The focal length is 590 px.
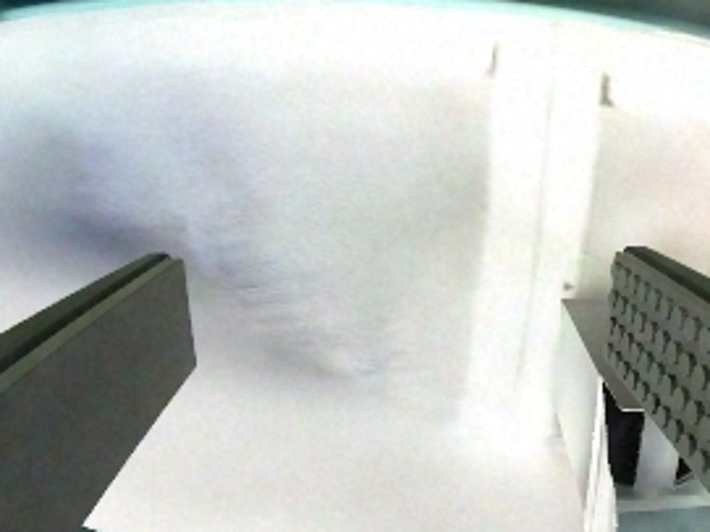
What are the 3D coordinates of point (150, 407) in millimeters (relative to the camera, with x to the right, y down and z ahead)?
(-30, 20, 82)

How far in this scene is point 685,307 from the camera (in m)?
0.067

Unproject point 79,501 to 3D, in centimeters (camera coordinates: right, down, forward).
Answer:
(-3.2, 2.6, 5.9)

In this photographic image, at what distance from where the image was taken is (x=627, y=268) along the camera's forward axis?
8.7cm

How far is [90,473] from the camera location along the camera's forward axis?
62 mm

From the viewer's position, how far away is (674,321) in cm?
6.9

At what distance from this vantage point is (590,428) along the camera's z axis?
238mm

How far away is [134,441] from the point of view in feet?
0.247

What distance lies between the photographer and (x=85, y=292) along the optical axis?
0.076 metres

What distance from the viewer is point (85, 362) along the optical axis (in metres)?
0.064

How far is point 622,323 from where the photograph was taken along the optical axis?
90 millimetres

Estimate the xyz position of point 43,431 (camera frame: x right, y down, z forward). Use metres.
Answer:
(-0.032, 0.016, 0.053)
